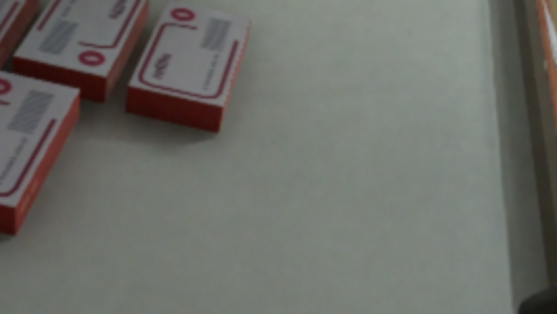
[request] Find the distance between the surface at 141,287 and the surface at 488,59. I need it in centimeters.
[reply] 21.1 cm
[request] What depth does the camera see the surface at 488,59 at? I need it in centimeters.
[reply] 41.9 cm
[request] Which is farther from the spot the photo was taken from, the surface at 290,13 or the surface at 88,51?
[reply] the surface at 290,13
[request] The surface at 24,206 vs the surface at 507,143: is the first one farther from the camera?
[reply] no
[request] Estimate how far from the lens the surface at 507,130 is. I need it in centimeters.
[reply] 37.9 cm
